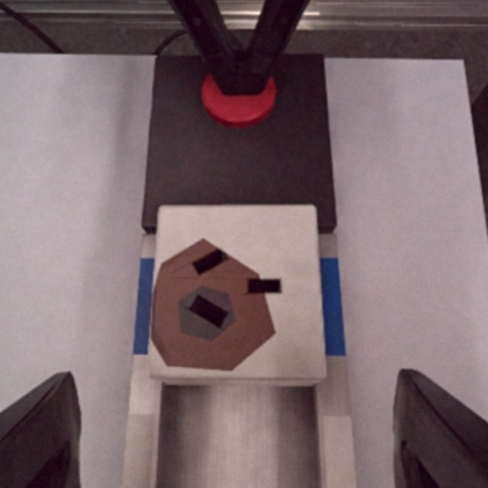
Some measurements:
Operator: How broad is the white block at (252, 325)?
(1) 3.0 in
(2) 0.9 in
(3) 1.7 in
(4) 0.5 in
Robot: 3
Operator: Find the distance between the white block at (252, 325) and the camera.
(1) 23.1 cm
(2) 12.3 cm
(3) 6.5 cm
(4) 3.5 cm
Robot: 2
